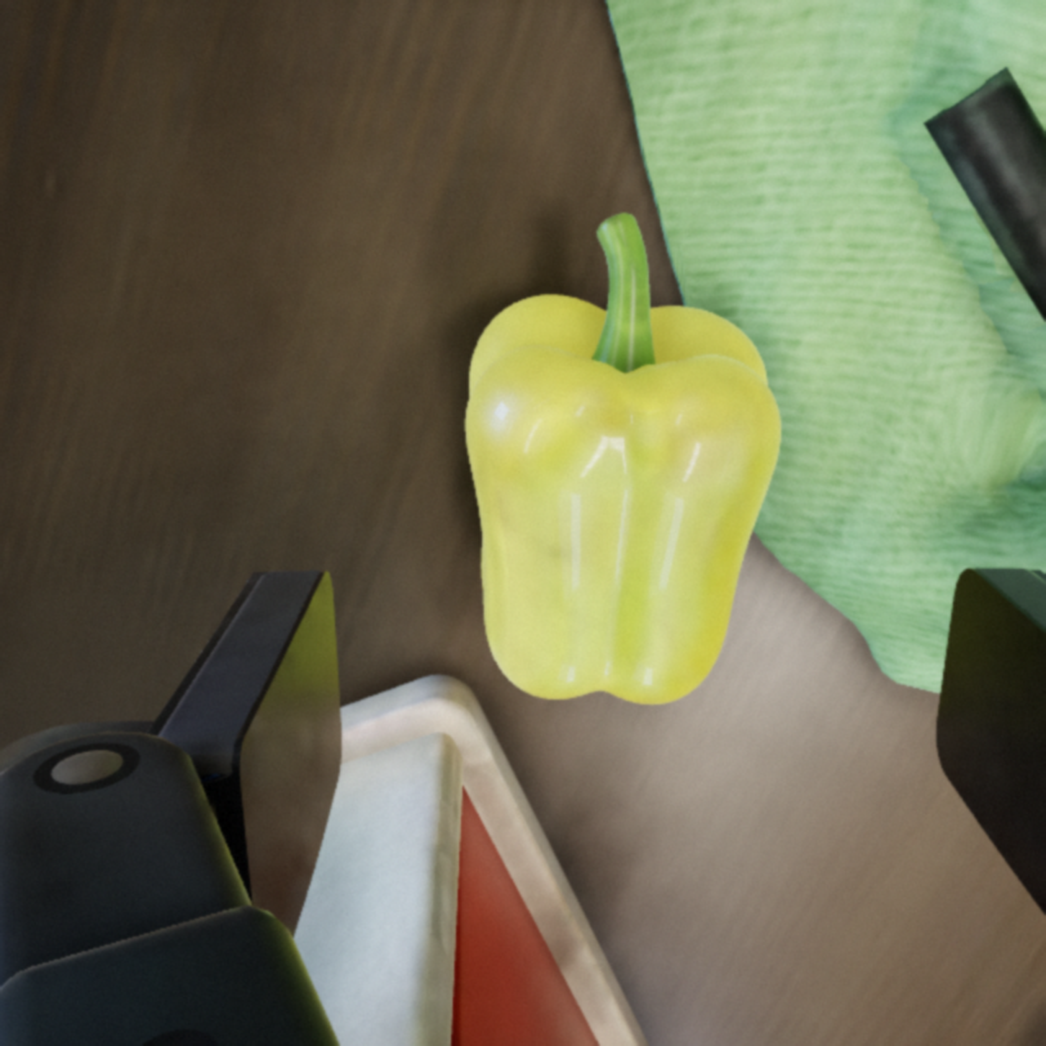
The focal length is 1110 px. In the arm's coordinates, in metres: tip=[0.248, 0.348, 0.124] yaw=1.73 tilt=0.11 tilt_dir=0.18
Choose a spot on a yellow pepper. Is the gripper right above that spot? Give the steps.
Yellow pepper: pixel (598, 464)
Spot straight below the gripper: (614, 517)
Offset right in the picture ≈ -0.002 m
Offset up in the picture ≈ 0.008 m
Picture right, in the arm's axes = (cos(yaw), sin(yaw)) = (cos(1.73), sin(1.73)) = (-0.159, 0.987)
Picture up, in the arm's axes = (-sin(yaw), cos(yaw)) = (-0.987, -0.159)
Move = offset right × picture right + offset up × picture up = -0.002 × (-0.159, 0.987) + 0.008 × (-0.987, -0.159) = (-0.008, -0.003) m
New position = tip + move = (0.248, 0.348) + (-0.008, -0.003) = (0.240, 0.345) m
Length of the move = √((-0.008)² + (-0.003)²) = 0.009 m
Lined up (within 0.02 m)? 0.009 < 0.02, so yes
